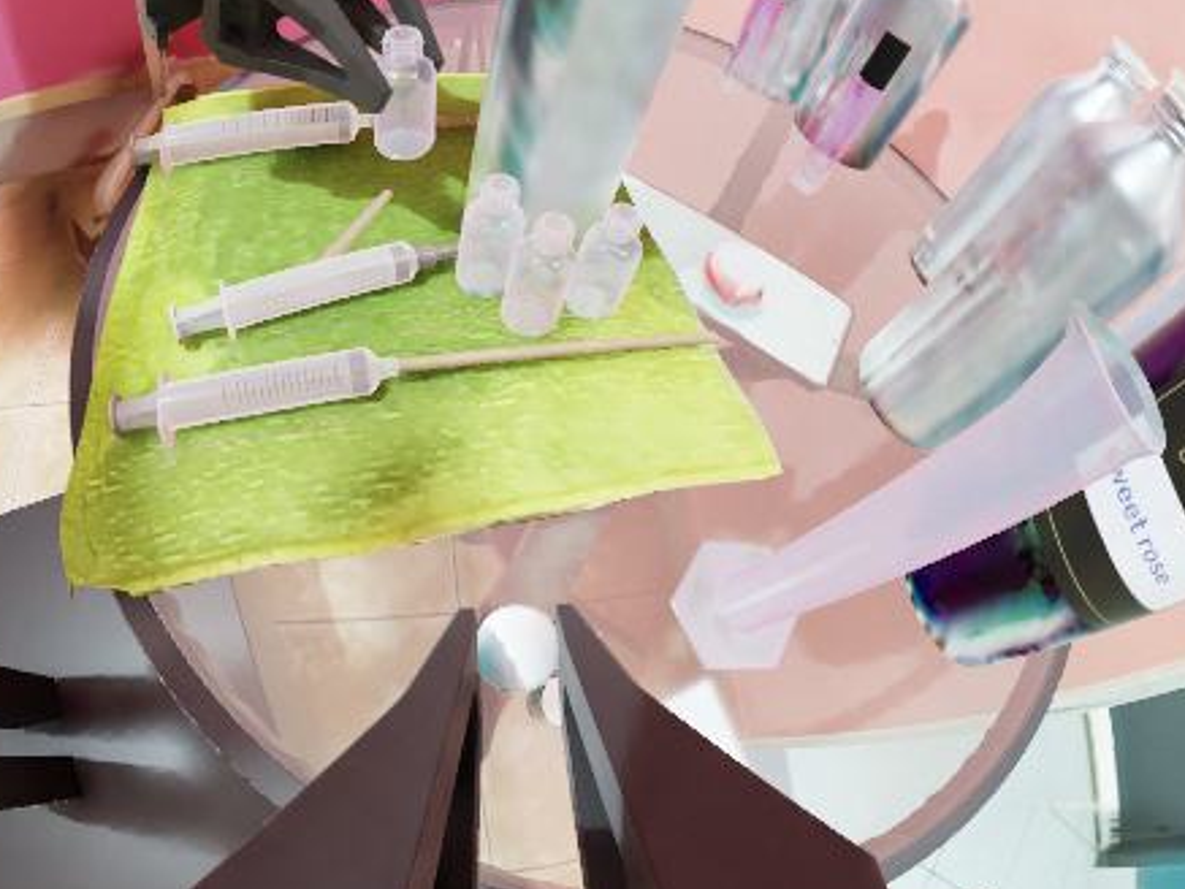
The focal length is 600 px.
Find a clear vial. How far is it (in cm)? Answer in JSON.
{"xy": [527, 288], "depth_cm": 20.7}
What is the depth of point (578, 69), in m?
0.164
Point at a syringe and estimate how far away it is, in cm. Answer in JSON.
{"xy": [310, 123], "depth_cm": 24.8}
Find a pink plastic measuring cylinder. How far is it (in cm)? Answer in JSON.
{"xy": [1039, 448], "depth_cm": 7.1}
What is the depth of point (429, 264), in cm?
23.1
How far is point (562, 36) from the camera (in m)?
0.155
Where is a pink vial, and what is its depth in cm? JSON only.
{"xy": [749, 55], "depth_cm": 34.2}
